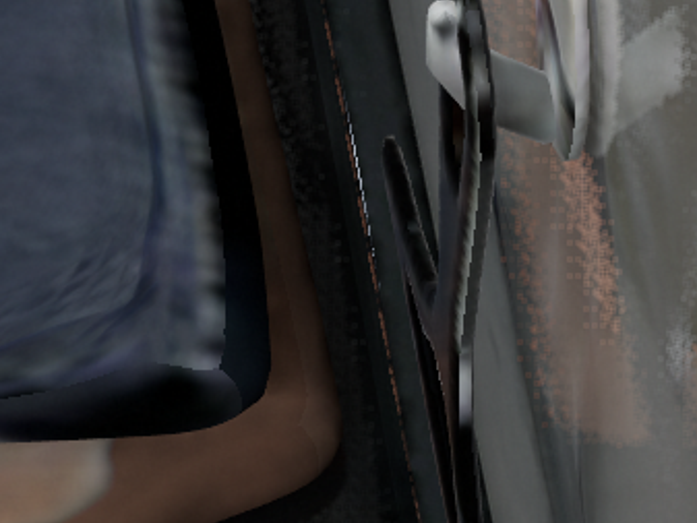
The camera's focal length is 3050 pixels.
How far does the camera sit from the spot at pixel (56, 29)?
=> From where the picture was taken, the spot at pixel (56, 29) is about 895 mm away.
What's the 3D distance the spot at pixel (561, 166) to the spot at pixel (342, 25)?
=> A string stretched from the spot at pixel (561, 166) to the spot at pixel (342, 25) would measure 371 mm.
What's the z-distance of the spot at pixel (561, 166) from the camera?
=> From the viewpoint of this photo, the spot at pixel (561, 166) is 575 mm away.
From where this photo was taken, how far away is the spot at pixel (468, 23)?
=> The z-distance from the camera to the spot at pixel (468, 23) is 508 mm.
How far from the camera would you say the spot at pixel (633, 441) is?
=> From where the picture was taken, the spot at pixel (633, 441) is about 533 mm away.
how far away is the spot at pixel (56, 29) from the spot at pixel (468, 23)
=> Straight-line distance, the spot at pixel (468, 23) to the spot at pixel (56, 29): 402 mm.
